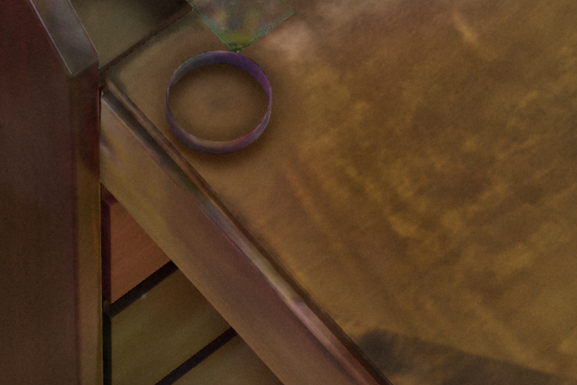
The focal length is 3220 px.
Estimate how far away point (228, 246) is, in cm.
168.4
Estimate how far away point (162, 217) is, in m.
1.74
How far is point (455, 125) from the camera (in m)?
1.68
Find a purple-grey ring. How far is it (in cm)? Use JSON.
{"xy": [217, 147], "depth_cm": 165.5}
